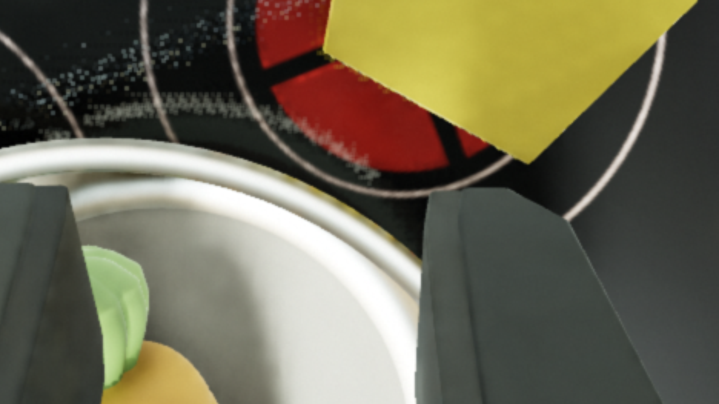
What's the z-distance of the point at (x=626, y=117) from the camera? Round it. Around 20 centimeters.
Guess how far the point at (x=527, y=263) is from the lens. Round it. The depth is 9 centimeters.
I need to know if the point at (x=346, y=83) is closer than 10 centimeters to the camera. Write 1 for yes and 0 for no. 0
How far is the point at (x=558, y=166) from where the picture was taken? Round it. It's 20 centimeters away.
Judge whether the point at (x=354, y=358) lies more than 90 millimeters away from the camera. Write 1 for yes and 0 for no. 1
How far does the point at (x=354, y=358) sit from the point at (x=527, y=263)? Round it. 12 centimeters or so.
